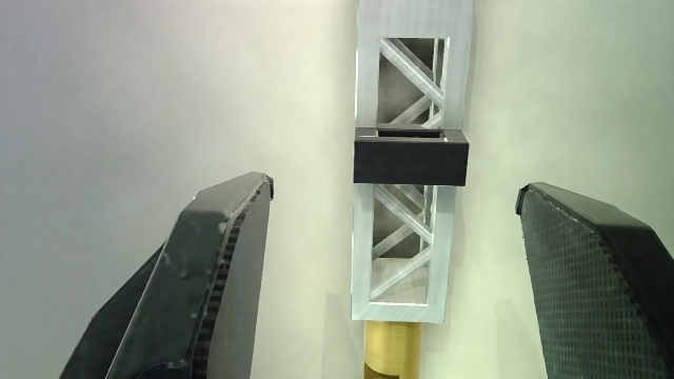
From where this photo was taken, how far away is the surface at (445, 180)? I need it in centimetres. Round it. 12 centimeters
Which is closer to the camera if you compare the surface at (614, 373) and the surface at (333, 27)? The surface at (614, 373)
At what distance from the camera does the surface at (349, 82) appear? I need it in centimetres. Round it. 14 centimeters
Depth of the surface at (429, 274) from the viewer? I need it in centimetres. Round it. 14 centimeters
What's the distance to the surface at (78, 337) from the camera position? I need it in centimetres. Round it. 17 centimeters
Using depth, how far is the surface at (445, 180) from the surface at (78, 337)? I need it in centimetres. Round it. 12 centimeters
